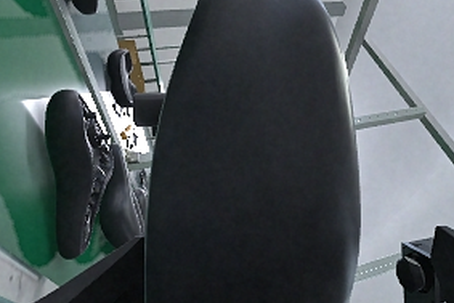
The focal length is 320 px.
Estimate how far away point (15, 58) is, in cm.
44.1
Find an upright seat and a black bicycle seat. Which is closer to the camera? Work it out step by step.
Upright seat: pixel (259, 180), depth ≈ 6.3 cm
Black bicycle seat: pixel (84, 193), depth ≈ 49.1 cm
Compare the depths: 6.3 < 49.1
Closer: upright seat
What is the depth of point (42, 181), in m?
0.465
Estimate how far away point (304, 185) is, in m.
0.066
